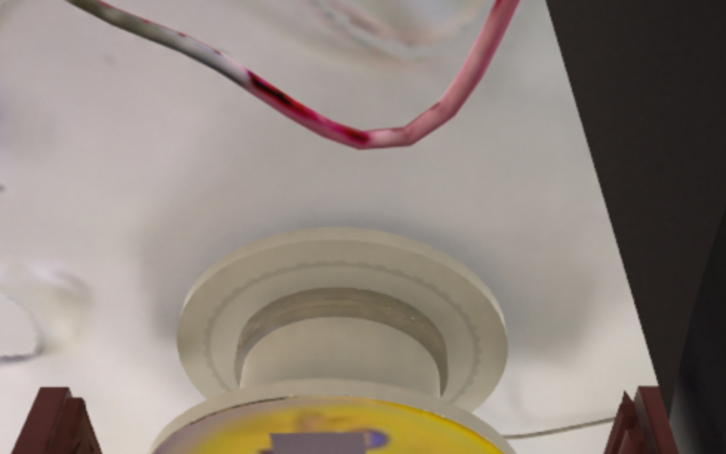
Between the spot at column 362, row 324 and the spot at column 326, row 417, what's the distance, in cm? Use a full sentence.
A straight line from the spot at column 362, row 324 to the spot at column 326, row 417 would be 2.2 cm long.

depth check: the spot at column 220, row 414 beyond the spot at column 240, row 331? Yes or no?
no

Where along the depth axis is the spot at column 412, row 300, counting from the camera, in cm? Use a full sentence.
The spot at column 412, row 300 sits 12.1 cm from the camera.

Can you tell how far the spot at column 326, row 417 is from the camera, in cm? Use a full sentence.
The depth of the spot at column 326, row 417 is 9.7 cm.

Please determine how far apart the spot at column 220, row 414 and the spot at column 240, row 331 are. (Unit: cm) Use a full sentence.
The vector from the spot at column 220, row 414 to the spot at column 240, row 331 has a length of 3.0 cm.

If you measured straight from the spot at column 191, row 313 to the spot at column 412, row 300 with a ruler, what would you get, in cm? Use a full sentence.
The real-world distance between the spot at column 191, row 313 and the spot at column 412, row 300 is approximately 3.3 cm.

Tell me the distance from the camera to the spot at column 191, row 313. (Unit: cm) Use a full sentence.
The camera is separated from the spot at column 191, row 313 by 12.4 cm.

please estimate depth for the spot at column 362, row 324
(Unit: cm) Use a full sentence.
The depth of the spot at column 362, row 324 is 11.6 cm.

